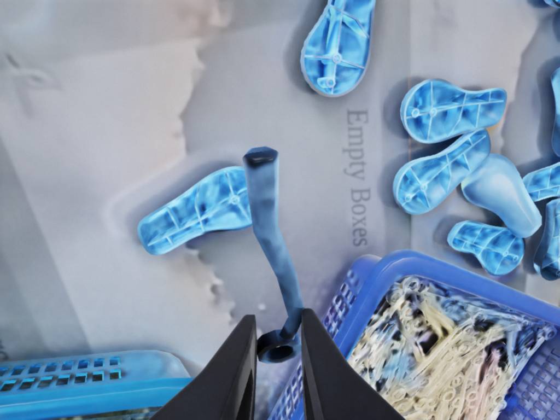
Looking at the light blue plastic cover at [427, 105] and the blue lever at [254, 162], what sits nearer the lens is the blue lever.
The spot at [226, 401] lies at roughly 6.8 centimetres from the camera.
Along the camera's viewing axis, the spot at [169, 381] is 18.0 centimetres out.
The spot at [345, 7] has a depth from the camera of 20.2 centimetres.
